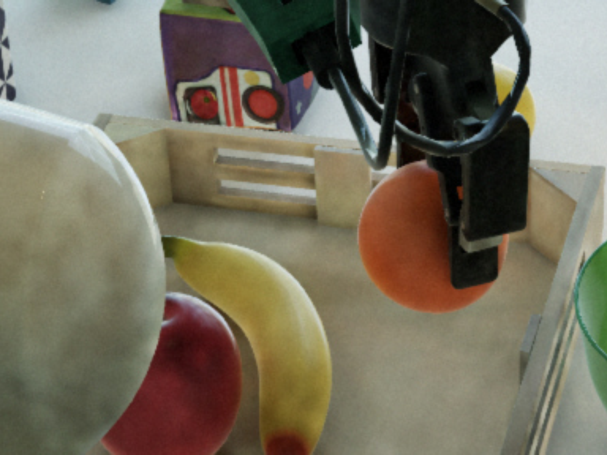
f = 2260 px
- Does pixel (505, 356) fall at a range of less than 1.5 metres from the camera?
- yes
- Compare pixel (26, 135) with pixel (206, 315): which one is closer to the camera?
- pixel (26, 135)
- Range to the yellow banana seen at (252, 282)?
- Looks like 1.131 metres.
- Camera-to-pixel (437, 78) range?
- Estimated at 0.980 metres.
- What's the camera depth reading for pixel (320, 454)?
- Maybe 1.075 metres.
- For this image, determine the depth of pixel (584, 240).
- 1.126 metres, roughly.
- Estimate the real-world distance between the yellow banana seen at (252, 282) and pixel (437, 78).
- About 0.196 metres, straight-line.
